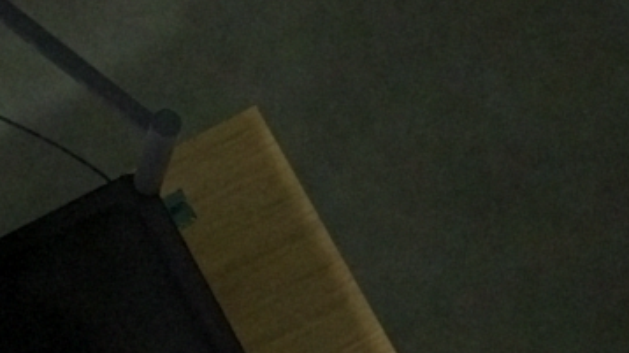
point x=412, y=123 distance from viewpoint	5.57 m
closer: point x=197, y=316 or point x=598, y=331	point x=197, y=316
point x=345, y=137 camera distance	5.55 m
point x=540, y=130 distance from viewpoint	5.59 m
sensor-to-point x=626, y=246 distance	5.56 m
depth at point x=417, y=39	5.60 m
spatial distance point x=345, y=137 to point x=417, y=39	0.18 m
